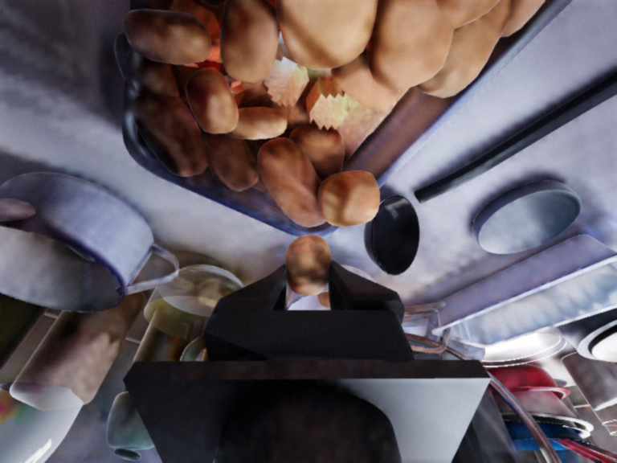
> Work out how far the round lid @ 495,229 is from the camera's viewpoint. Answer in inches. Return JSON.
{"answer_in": 10.4}
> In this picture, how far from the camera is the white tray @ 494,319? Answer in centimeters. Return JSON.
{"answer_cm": 40.5}
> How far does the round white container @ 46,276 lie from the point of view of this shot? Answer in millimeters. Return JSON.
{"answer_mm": 276}
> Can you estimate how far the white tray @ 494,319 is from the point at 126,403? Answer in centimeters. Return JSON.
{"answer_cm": 51.8}
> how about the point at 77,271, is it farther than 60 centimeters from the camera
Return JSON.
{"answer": false}
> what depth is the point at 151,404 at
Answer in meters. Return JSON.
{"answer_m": 0.076}
